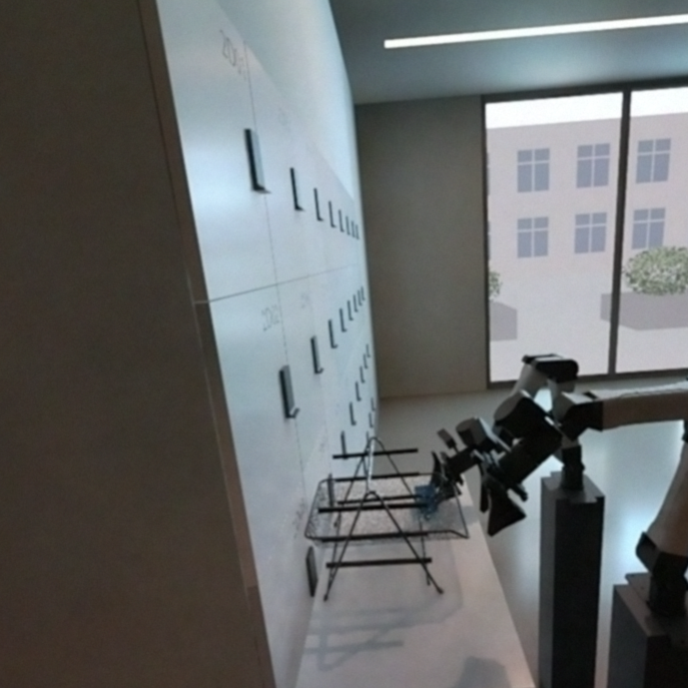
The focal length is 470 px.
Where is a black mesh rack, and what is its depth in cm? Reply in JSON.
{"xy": [389, 536], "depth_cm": 96.7}
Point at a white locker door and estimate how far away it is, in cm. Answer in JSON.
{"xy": [269, 469], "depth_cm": 83.2}
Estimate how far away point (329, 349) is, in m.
1.65
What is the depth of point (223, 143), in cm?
71.2
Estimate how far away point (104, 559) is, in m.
0.72
